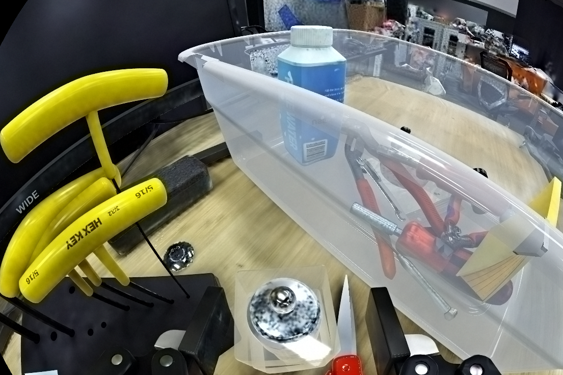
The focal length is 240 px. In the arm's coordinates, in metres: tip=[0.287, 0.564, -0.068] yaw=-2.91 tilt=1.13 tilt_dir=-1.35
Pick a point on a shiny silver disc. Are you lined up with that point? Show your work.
Shiny silver disc: pixel (173, 258)
Going straight down, the gripper lands at: (297, 305)
Error right in the picture ≈ -0.111 m
Error up in the picture ≈ 0.050 m
Picture right, in the arm's axes = (cos(yaw), sin(yaw)) = (cos(-2.91), sin(-2.91)) = (-0.973, -0.230)
Picture up, in the arm's axes = (-sin(yaw), cos(yaw)) = (0.230, -0.973)
Move = error right × picture right + error up × picture up = -0.111 × (-0.973, -0.230) + 0.050 × (0.230, -0.973) = (0.120, -0.023) m
Goal = tip + move = (0.287, 0.564) + (0.120, -0.023) = (0.407, 0.541) m
Distance to move = √(0.120² + (-0.023)²) = 0.122 m
Lined up (within 0.02 m)? 0.122 ≥ 0.02, so no
